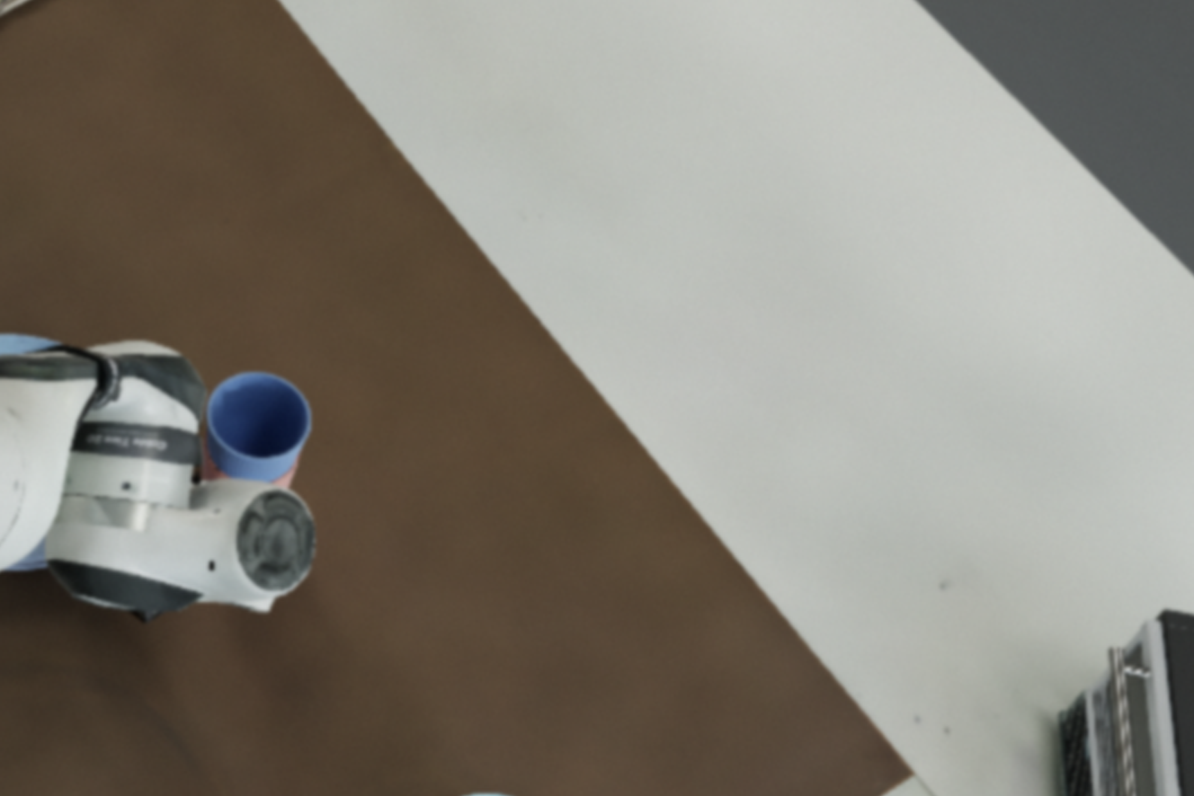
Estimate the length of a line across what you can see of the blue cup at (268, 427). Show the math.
True span ≈ 8.7 cm
Opposite edges: (207, 427), (310, 427)
Span in pixels = 310 − 207 = 103 px
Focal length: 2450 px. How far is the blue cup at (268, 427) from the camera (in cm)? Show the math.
Depth = focal length × true span ÷ span in pixels = 2450 × 8.7 ÷ 103 = 206.9 cm
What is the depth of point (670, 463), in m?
2.151
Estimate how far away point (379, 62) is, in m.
2.392
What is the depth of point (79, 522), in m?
1.664
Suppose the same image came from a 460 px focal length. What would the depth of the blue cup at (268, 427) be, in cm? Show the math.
Depth = focal length × true span ÷ span in pixels = 460 × 8.7 ÷ 103 = 38.9 cm
